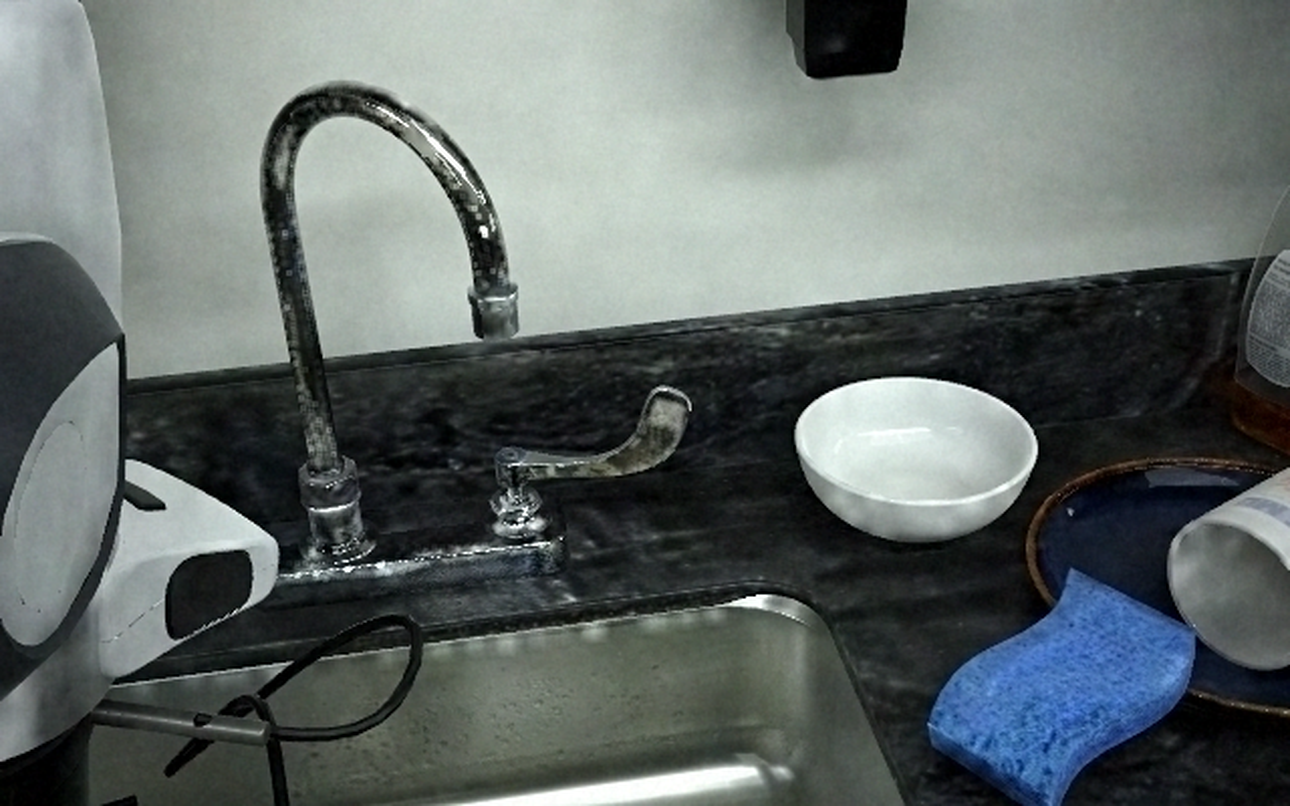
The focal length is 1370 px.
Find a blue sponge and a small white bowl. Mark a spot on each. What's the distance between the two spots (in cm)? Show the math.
Blue sponge: at (1026, 696), depth ~ 63.7 cm
Small white bowl: at (881, 468), depth ~ 85.0 cm
Difference across the image ~ 10.0 cm
Depth difference = 85.0 - 63.7 = 21.3 cm
Distance = sqrt(difference across the image**2 + depth difference**2) = sqrt(10.0**2 + 21.3**2) = 23.5 cm
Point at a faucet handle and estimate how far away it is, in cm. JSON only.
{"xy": [666, 412], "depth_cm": 74.1}
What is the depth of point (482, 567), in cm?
77.1
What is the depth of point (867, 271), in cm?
84.1
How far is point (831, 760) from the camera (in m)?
0.774
